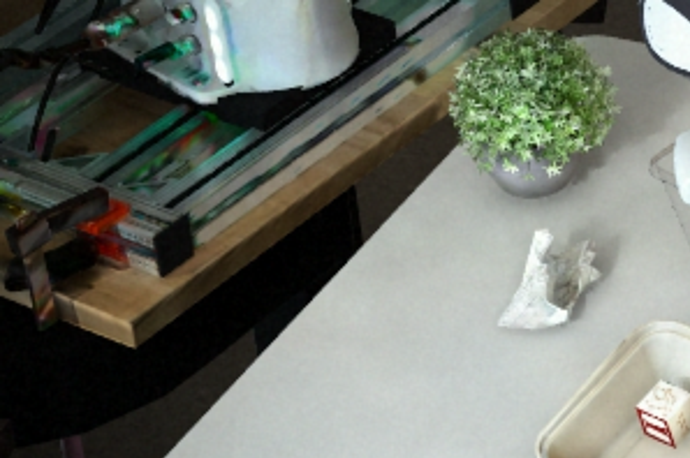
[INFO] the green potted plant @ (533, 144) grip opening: 0.12 metres
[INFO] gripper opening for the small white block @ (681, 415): 0.04 metres
